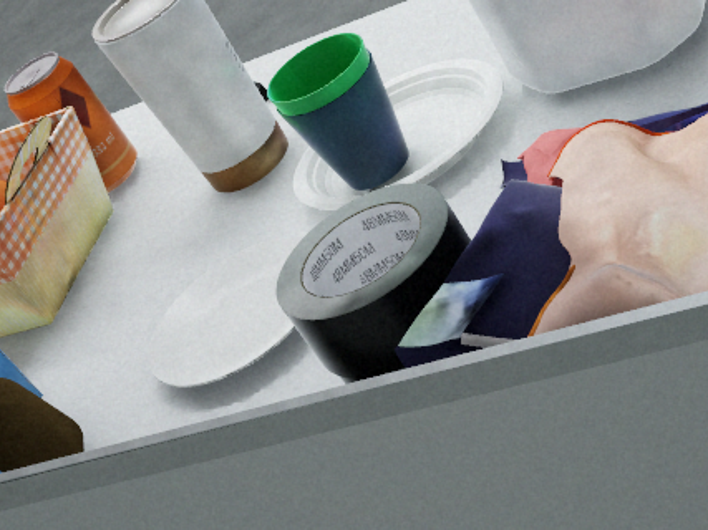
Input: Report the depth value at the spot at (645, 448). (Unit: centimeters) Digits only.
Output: 72.3
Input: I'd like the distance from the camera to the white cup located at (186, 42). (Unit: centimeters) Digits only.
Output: 117.8
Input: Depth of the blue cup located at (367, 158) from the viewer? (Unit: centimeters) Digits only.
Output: 111.9
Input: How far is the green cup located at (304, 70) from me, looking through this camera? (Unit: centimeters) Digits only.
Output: 114.8
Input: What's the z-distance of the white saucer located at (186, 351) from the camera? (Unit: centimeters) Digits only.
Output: 109.3
